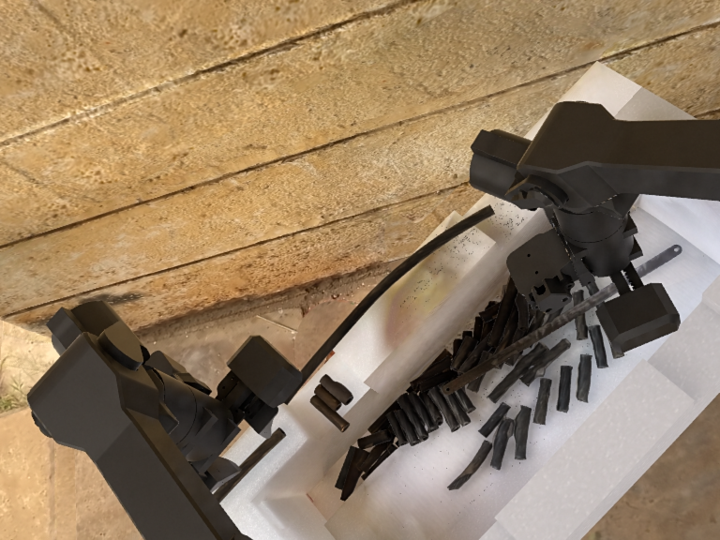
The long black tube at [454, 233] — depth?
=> 83.0 cm.
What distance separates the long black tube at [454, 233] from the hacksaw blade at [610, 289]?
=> 18.9 cm.
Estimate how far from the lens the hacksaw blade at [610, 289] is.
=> 87.1 cm.
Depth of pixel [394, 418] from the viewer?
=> 90.4 cm.
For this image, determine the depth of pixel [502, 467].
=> 85.8 cm.
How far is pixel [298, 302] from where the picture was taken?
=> 146.1 cm.
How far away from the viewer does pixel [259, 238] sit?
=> 122.3 cm.
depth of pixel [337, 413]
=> 84.1 cm.
